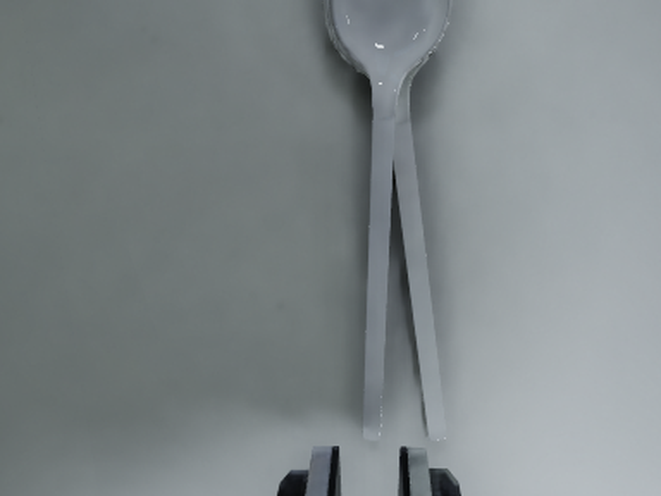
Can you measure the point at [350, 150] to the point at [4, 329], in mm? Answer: They're about 119 millimetres apart.
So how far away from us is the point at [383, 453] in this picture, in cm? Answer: Looks like 18.1 centimetres.
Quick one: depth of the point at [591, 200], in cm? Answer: Roughly 18.2 centimetres.
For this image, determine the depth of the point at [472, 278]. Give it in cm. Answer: It's 18.3 centimetres away.
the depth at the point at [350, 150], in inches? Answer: I'd say 7.4 inches.
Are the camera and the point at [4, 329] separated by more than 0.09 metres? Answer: Yes.
